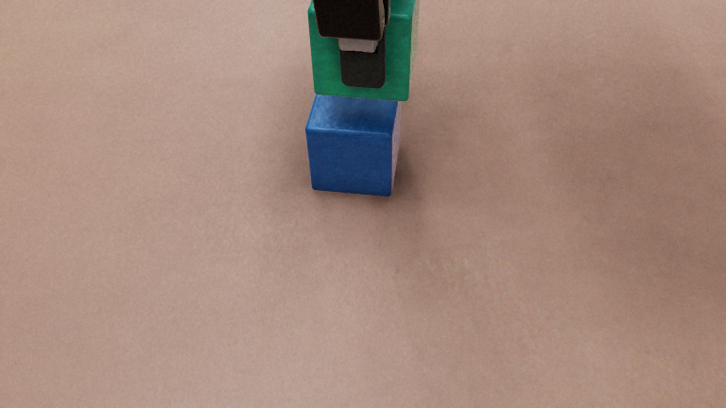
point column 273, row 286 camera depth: 0.377 metres
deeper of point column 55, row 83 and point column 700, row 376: point column 55, row 83
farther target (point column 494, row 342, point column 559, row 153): point column 559, row 153
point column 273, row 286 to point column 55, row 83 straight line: 0.247 metres
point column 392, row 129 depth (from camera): 0.384 metres
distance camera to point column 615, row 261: 0.383 metres
